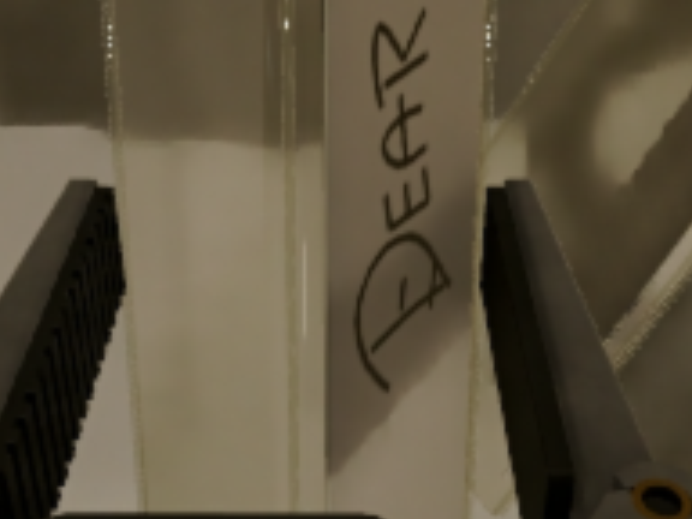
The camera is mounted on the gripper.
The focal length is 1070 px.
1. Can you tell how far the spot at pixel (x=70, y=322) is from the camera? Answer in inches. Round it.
6 in from the camera.
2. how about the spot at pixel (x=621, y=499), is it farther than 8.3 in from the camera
No.
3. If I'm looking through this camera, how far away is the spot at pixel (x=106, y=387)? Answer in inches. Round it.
The depth is 11 in.
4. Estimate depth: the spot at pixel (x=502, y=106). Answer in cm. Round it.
Roughly 24 cm from the viewpoint.
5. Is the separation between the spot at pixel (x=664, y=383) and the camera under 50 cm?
Yes.
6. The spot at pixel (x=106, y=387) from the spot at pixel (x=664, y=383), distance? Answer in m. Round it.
About 0.14 m apart.
